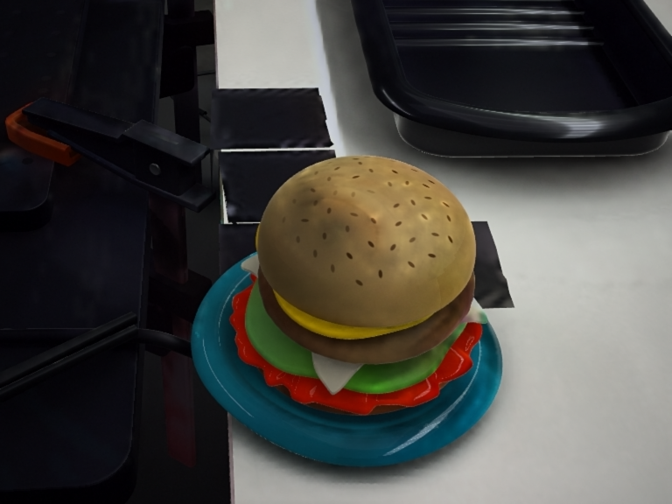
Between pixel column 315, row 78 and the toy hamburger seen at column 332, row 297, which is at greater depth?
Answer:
Pixel column 315, row 78.
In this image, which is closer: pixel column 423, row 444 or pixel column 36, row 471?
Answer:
Pixel column 423, row 444.
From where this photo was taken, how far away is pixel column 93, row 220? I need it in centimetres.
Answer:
44.3 cm.
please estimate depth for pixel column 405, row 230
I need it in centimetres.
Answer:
27.0 cm.
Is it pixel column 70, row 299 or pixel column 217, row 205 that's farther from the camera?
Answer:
Pixel column 217, row 205.
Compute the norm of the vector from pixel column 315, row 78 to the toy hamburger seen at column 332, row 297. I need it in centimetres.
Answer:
22.6 cm.
